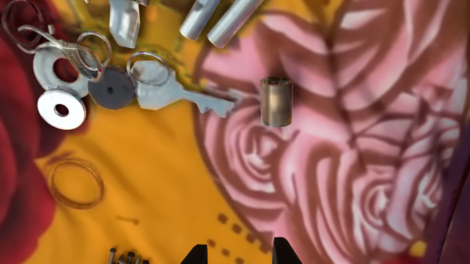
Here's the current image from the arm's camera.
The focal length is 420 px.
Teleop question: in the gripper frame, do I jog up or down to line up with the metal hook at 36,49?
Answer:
Up
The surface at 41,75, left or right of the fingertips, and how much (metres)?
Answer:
Left 0.094 m
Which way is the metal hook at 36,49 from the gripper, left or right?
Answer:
Left
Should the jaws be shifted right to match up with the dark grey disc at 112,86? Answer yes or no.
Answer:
No
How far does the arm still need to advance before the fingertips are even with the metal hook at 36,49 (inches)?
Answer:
3.8 in
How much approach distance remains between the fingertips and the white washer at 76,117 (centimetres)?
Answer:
9.6 cm
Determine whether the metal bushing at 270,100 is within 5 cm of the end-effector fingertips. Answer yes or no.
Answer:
No
